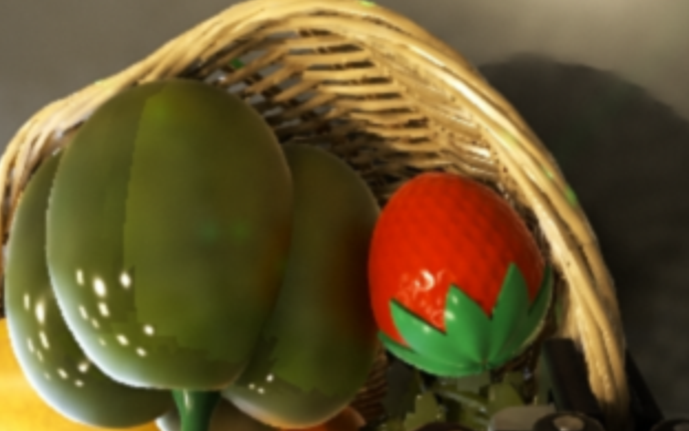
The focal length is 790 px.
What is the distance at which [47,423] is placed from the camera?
9.05 inches

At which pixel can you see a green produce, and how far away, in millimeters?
[173, 299], 161 millimeters

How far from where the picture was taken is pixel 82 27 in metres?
0.318

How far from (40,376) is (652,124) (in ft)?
0.509

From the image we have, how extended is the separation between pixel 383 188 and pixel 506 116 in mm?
88

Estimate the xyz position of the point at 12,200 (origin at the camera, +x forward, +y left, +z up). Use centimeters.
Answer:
(24.7, 9.6, 0.3)

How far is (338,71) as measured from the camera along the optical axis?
0.188m

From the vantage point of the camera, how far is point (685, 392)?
0.198m

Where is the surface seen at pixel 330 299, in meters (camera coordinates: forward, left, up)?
(0.182, 0.003, -0.020)

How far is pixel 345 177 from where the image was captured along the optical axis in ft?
0.674

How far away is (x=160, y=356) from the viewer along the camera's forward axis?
16.1 centimetres

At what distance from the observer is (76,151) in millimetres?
178

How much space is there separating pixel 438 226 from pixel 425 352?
29 millimetres

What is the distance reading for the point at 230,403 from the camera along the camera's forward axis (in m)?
0.194

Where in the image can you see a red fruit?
(460, 288)
